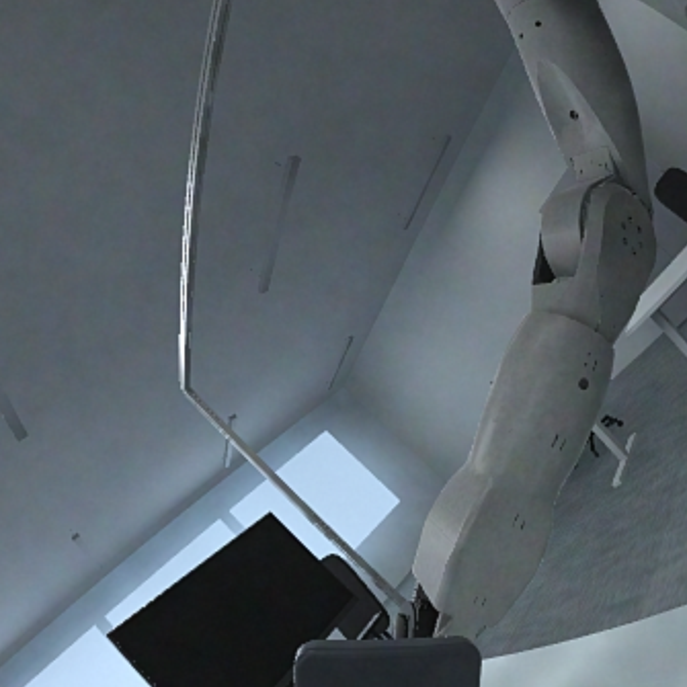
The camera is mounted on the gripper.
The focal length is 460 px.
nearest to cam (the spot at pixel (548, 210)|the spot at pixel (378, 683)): The spot at pixel (378, 683).
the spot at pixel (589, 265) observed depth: 37 cm.
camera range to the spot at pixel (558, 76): 40 cm.
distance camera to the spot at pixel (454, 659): 7 cm.
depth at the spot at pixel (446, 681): 7 cm.
